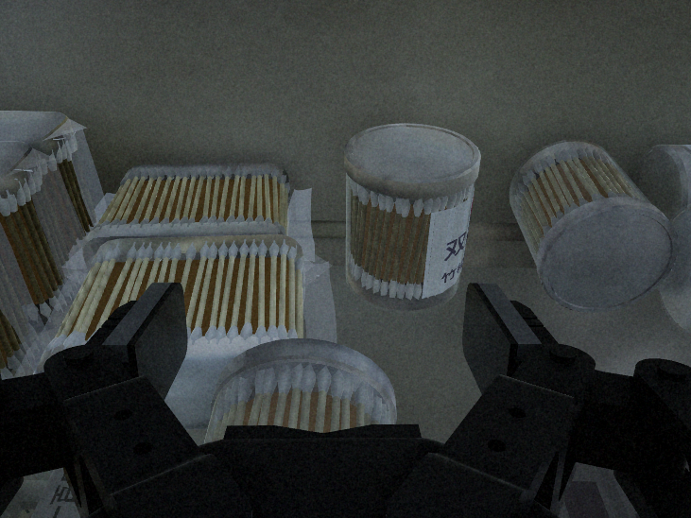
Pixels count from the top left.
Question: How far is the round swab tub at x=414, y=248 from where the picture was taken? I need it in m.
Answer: 0.239 m

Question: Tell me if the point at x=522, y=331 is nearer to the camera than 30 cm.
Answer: Yes

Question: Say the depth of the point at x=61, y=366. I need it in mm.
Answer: 103 mm

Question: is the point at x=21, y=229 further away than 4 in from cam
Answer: Yes

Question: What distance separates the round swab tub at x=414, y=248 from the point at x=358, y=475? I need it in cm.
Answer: 16.7 cm

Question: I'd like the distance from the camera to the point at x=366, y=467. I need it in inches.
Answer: 3.1 in

